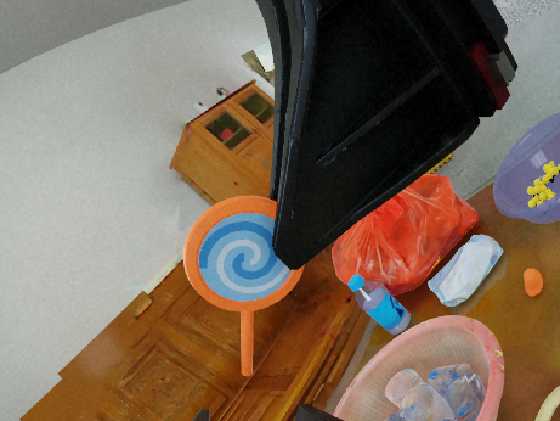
Input: The water bottle seen at <395, 316> closer than the translucent cup seen at <402, 383>?
Options: No | Yes
Output: No
Input: Of the tissue packet seen at <465, 263> and the toy lollipop seen at <226, 271>, which lies nearer to the camera?
Options: the toy lollipop | the tissue packet
Output: the toy lollipop
Input: What is the true 3D distance from the translucent cup seen at <402, 383> to the water bottle seen at <395, 316>?
Options: 7 in | 2 in | 16 in | 3 in
Output: 7 in
Input: For this photo, is point <485, 411> or point <362, 125> closer to the camera?
Options: point <362, 125> | point <485, 411>
Output: point <362, 125>
